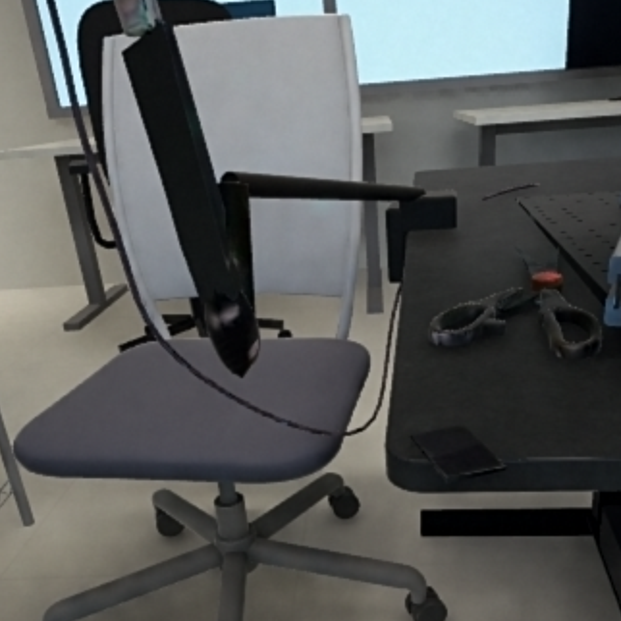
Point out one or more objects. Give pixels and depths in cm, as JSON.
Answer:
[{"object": "scissors", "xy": [486, 315], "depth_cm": 42.0}, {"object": "office chair", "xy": [157, 407], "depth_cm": 98.4}]

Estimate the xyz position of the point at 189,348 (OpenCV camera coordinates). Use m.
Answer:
(-0.214, 0.073, 1.231)

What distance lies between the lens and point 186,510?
1.295m

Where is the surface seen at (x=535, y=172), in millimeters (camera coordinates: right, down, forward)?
(347, -206, 1074)

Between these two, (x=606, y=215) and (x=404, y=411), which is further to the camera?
(x=606, y=215)

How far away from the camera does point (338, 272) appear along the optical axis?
47.52 inches

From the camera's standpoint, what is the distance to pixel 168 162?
0.372 m

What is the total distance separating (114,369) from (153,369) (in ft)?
0.245

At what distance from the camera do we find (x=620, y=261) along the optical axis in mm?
357

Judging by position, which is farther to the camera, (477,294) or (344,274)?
(344,274)

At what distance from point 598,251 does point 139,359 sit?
845mm

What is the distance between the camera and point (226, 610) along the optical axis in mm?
1003

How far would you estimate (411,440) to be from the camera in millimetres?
297

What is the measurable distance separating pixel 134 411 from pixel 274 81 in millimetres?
604

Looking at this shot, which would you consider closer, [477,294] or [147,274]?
[477,294]

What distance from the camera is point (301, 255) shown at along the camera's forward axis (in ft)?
4.052

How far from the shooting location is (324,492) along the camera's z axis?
1.354m

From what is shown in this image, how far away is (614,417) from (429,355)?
119 mm
